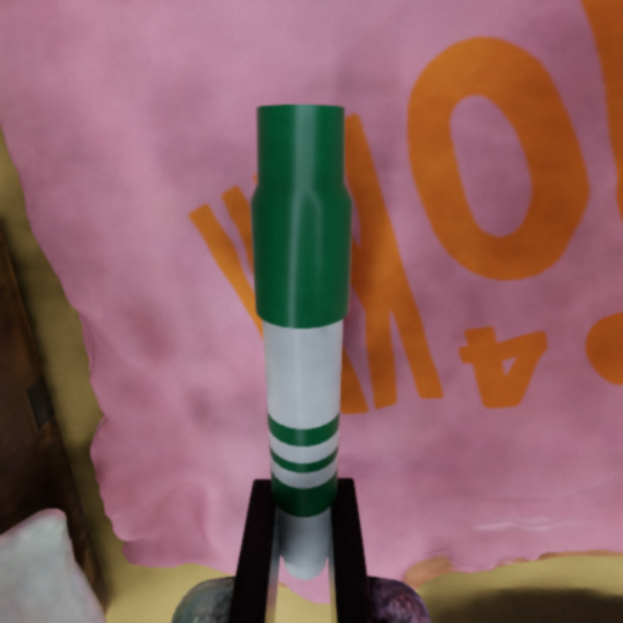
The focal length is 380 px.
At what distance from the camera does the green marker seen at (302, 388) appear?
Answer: 7.8 centimetres
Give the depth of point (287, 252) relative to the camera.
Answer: 6.5 centimetres
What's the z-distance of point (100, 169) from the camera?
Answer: 10.4 centimetres
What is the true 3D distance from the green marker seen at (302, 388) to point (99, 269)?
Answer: 8.0 centimetres
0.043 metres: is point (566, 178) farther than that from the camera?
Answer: Yes
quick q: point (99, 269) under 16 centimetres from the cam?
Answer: Yes
